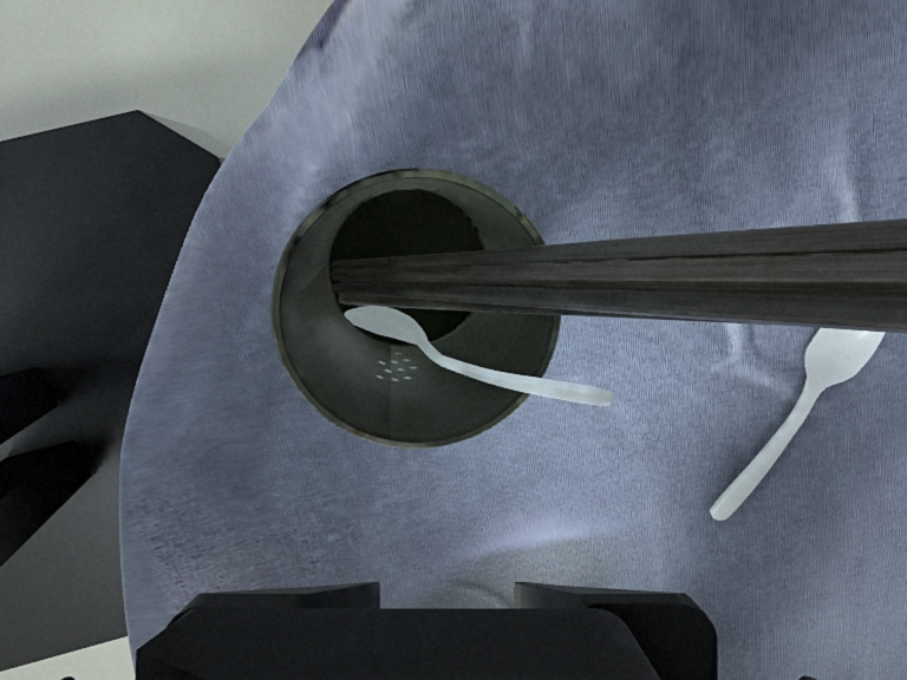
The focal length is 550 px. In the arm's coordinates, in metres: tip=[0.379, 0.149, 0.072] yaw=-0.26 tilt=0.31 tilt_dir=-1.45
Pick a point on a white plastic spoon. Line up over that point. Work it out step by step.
White plastic spoon: at (835, 350)
Where the gripper would land: (418, 415)
Offset right in the picture ~ 0.230 m
Offset up in the picture ~ 0.028 m
Picture right, in the arm's axes = (cos(yaw), sin(yaw)) = (cos(-0.26), sin(-0.26)) = (0.966, -0.257)
Picture up, in the arm's axes = (-sin(yaw), cos(yaw)) = (0.257, 0.966)
Move = offset right * picture right + offset up * picture up = 0.230 * (0.966, -0.257) + 0.028 * (0.257, 0.966) = (0.229, -0.032) m
Goal = tip + move = (0.379, 0.149) + (0.229, -0.032) = (0.608, 0.117) m
Length of the move = sqrt(0.229**2 + (-0.032)**2) = 0.231 m
Lined up before moving (within 0.02 m)? 0.231 >= 0.02, so no
